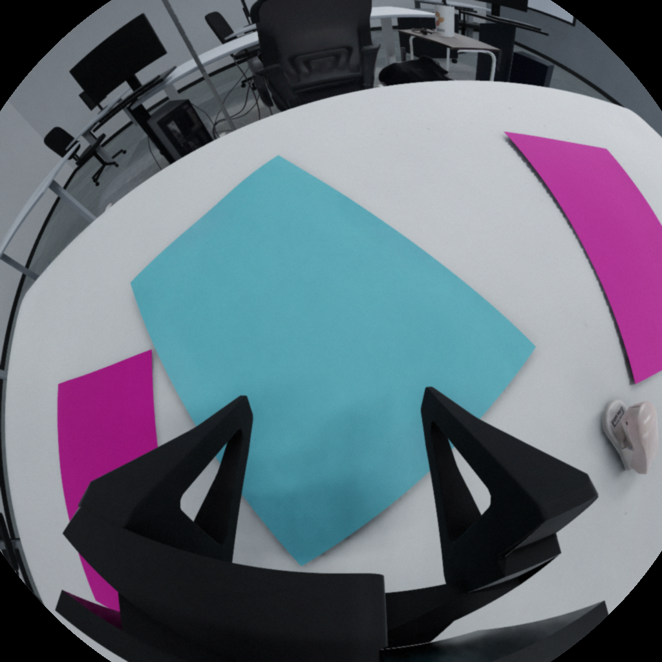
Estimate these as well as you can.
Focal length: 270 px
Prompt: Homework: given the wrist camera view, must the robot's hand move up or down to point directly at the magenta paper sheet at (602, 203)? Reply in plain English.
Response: I'd say up.

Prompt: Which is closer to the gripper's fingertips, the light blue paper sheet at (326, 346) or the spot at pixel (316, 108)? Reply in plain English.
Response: The light blue paper sheet at (326, 346).

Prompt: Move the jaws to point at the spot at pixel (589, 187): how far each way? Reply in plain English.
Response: Move 29.1 centimetres right and 13.7 centimetres up.

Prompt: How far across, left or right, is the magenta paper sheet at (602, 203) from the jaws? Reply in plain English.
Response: It's 29.9 centimetres right.

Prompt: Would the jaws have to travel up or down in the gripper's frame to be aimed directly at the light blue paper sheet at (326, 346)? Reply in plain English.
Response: It's down.

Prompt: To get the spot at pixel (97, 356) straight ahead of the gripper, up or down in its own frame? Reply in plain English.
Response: Move the gripper down.

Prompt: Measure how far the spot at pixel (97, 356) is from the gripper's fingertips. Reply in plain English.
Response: About 29.1 centimetres from the spot at pixel (97, 356).

